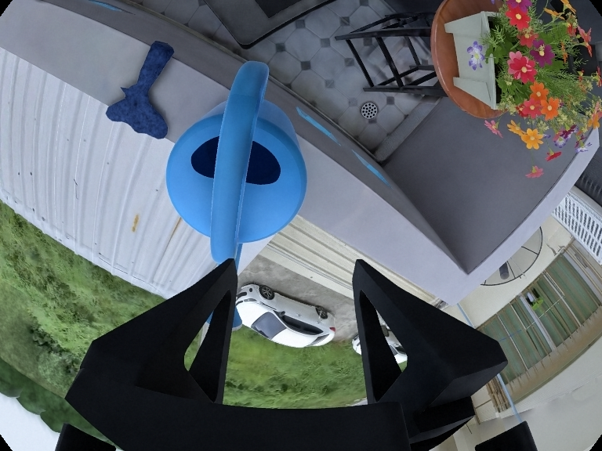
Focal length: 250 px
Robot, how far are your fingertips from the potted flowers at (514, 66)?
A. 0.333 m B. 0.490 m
A
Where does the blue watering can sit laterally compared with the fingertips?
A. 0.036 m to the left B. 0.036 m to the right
A
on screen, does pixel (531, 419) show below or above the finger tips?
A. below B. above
A
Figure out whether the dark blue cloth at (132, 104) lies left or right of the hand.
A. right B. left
B
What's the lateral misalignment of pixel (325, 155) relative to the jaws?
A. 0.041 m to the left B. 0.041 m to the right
B
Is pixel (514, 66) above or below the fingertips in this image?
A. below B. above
B
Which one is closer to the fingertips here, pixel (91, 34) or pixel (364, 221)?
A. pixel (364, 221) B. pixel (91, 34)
A
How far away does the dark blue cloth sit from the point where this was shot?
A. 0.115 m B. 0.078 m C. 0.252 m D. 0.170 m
C
